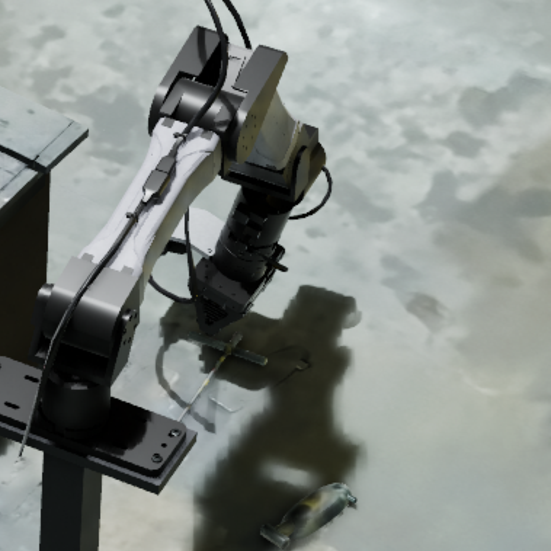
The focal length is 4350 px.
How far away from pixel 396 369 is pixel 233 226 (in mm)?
262

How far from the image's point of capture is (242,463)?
4389mm

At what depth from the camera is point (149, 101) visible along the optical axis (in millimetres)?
4803

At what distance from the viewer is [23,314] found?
4397mm

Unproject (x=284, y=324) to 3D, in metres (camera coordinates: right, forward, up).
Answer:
(0.009, 4.546, -0.052)

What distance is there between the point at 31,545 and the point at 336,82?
0.803m

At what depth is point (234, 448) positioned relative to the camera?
4404mm

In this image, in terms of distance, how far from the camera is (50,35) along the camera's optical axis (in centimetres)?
487.7

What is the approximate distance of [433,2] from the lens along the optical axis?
4.965 m

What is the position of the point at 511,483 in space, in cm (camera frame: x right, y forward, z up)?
(23.8, 439.2, -21.0)

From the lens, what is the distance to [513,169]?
4755 millimetres

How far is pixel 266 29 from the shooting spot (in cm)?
490.9

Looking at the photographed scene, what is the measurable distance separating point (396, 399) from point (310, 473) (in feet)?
0.475

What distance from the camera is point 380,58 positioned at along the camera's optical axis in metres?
4.883

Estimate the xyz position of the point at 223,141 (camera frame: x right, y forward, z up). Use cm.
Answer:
(-4.8, 403.4, 12.4)

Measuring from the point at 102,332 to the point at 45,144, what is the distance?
0.427 meters
